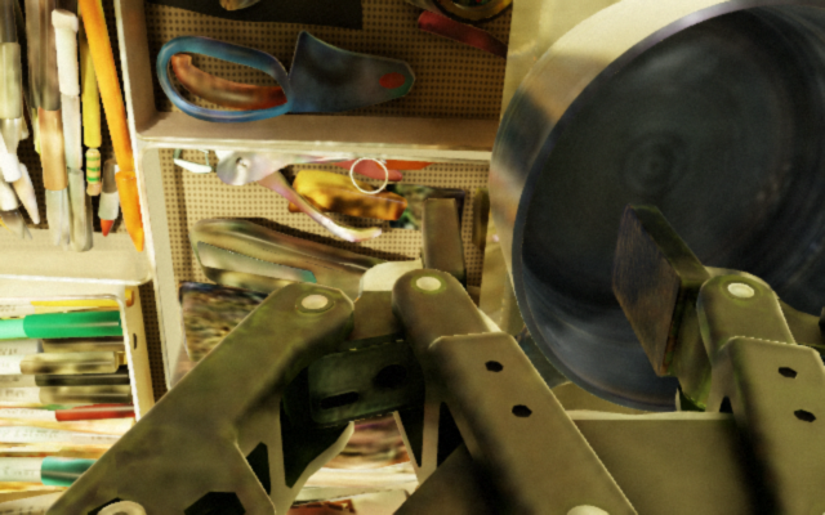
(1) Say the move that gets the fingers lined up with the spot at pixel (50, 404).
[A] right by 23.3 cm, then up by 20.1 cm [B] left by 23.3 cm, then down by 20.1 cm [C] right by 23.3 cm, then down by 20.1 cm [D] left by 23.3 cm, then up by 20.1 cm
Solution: B
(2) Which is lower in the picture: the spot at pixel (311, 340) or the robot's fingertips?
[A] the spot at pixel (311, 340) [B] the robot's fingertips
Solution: A
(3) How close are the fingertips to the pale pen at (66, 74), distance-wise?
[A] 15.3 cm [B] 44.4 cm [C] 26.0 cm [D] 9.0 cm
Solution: C
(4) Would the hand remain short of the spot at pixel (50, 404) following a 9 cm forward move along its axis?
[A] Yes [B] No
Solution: A
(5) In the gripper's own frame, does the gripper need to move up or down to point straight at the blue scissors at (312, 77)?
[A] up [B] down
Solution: B
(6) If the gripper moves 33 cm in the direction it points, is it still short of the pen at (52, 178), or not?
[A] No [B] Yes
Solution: A
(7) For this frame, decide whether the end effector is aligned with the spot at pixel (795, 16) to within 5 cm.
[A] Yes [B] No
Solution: B
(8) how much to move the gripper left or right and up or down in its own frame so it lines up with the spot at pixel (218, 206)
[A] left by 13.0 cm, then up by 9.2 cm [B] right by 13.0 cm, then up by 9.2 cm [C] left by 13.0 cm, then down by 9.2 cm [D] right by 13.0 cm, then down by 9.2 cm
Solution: C
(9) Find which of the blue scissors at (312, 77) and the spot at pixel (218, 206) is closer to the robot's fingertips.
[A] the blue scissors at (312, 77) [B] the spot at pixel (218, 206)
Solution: A
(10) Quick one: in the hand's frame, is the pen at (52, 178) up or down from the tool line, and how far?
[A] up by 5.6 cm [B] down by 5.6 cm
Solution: B
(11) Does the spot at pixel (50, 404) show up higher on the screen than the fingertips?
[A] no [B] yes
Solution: A
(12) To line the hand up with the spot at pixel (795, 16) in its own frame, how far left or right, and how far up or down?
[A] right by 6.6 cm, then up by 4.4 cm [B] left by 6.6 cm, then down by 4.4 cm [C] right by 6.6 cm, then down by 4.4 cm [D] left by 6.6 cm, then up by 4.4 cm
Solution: A
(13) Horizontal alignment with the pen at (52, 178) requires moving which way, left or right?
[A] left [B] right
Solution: A
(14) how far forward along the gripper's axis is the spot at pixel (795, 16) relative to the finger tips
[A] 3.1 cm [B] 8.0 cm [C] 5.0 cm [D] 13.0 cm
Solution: A
